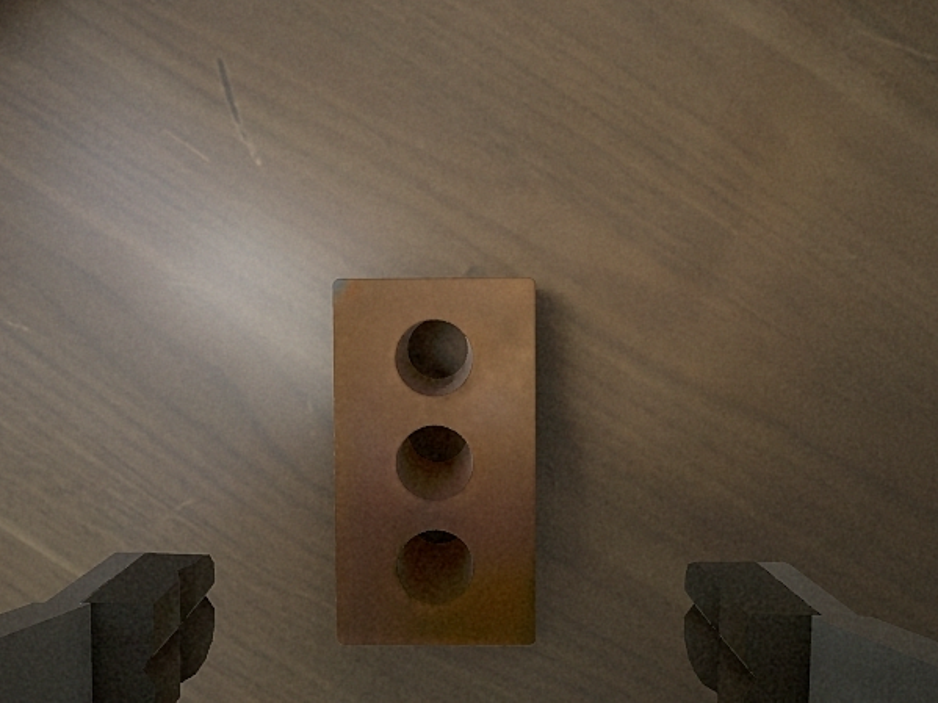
end effector tip to the spot at pixel (912, 66) distance	8.7 inches
Image-frame vertical shift to point the jaws at the spot at pixel (52, 94)	Up
the brown toy brick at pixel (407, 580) lateral offset from the fingertips	Left 0.5 inches
L/R of the spot at pixel (52, 94) w.r.t. gripper	Left
the spot at pixel (638, 553) sideways correction	Right 2.6 inches
